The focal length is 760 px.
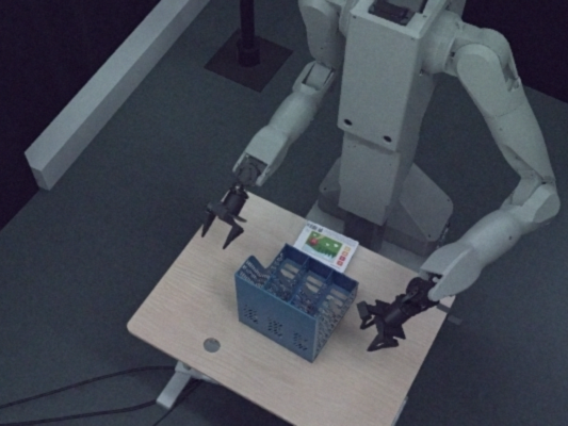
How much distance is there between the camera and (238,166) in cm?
213.8

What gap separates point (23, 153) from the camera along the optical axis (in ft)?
10.020

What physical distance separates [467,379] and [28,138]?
203.6cm

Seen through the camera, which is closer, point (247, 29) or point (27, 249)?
point (27, 249)

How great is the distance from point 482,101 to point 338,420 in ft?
3.049

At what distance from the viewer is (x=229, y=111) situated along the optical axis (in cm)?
353.4

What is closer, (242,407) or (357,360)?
(357,360)

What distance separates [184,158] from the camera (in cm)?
337.6

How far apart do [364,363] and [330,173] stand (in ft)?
3.059

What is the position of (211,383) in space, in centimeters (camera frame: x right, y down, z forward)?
(-26.6, 62.8, 279.1)

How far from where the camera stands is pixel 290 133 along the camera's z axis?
7.255 ft

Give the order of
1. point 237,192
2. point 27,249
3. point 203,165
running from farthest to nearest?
point 203,165 > point 27,249 > point 237,192

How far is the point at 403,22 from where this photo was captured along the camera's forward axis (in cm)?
173.2

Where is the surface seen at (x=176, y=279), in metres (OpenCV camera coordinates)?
(-0.326, 0.202, 2.306)

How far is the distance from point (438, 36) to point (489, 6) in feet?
5.848

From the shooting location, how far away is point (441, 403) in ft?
9.050

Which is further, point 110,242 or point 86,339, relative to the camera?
point 110,242

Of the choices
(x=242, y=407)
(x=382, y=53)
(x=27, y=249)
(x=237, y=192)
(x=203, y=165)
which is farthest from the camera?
(x=203, y=165)

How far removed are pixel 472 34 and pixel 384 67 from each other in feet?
0.736

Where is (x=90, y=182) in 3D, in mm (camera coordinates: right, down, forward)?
(-839, -131, 3295)

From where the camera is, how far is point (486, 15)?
3463mm

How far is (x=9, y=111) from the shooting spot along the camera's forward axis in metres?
3.031

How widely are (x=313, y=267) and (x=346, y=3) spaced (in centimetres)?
80.2
